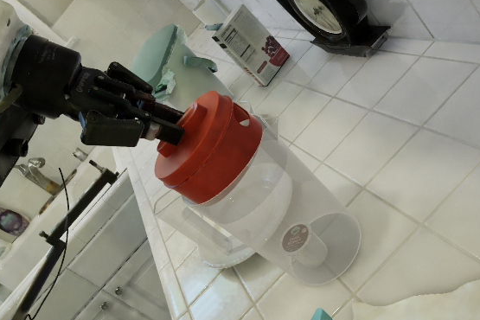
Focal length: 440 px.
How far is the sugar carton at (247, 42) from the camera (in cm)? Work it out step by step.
True span ~ 17.3 cm
Endpoints: (225, 19), (276, 73)
Span in the image = sqrt((276 - 225)**2 + (73 - 19)**2) = 74 px
Depth = focal length * true span / span in the image = 440 * 17.3 / 74 = 102.9 cm
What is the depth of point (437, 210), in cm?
49.4
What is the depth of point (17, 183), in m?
1.99
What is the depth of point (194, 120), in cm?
46.0
